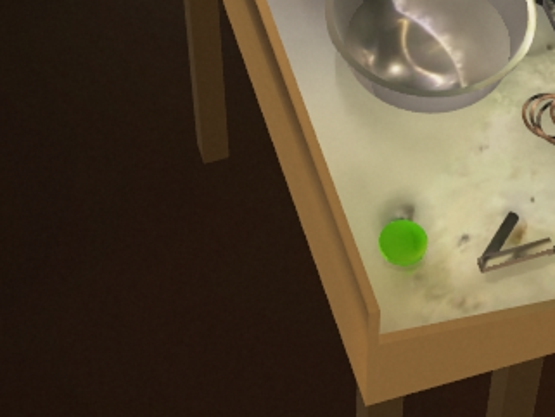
The actual distance between the long thin metal rod at pixel (531, 251) and the steel bowl at pixel (433, 19) is close to 0.33 m.
Seen from the camera, the steel bowl at pixel (433, 19) lies at a depth of 2.48 m.
The camera's distance to the long thin metal rod at pixel (531, 251) comes out to 2.30 m.
In this image, the depth of pixel (353, 44) is roughly 2.45 m.
The camera sees pixel (481, 30) at a depth of 2.47 m.
The distance separating pixel (440, 94) and pixel (421, 99) is roughly 0.03 m.
